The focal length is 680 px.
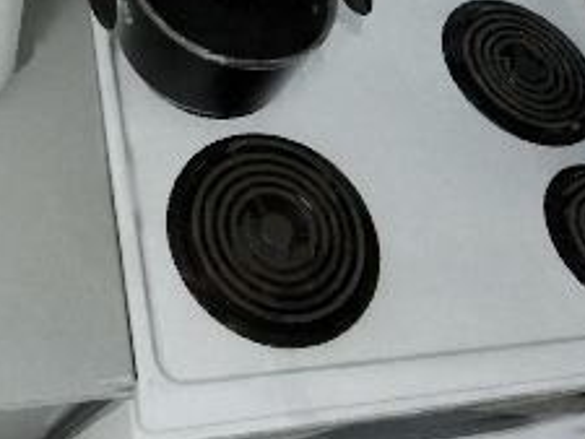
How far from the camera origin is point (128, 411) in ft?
2.126

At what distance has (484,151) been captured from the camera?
89.9cm

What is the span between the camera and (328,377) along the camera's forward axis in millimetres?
694

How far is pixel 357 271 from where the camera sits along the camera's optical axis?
74.2 cm

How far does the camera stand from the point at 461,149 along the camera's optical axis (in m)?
0.886

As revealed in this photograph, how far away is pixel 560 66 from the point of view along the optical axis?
1.001 metres

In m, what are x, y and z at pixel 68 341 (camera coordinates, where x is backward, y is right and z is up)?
(-0.594, -0.200, -0.109)

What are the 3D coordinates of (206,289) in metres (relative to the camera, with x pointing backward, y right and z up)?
(-0.688, -0.089, -0.068)

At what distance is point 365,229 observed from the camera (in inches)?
30.65

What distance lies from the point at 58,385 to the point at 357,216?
1.183 feet

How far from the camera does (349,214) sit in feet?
2.600

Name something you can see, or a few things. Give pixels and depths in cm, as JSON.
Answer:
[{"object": "big black pot", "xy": [201, 84], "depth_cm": 67.2}]
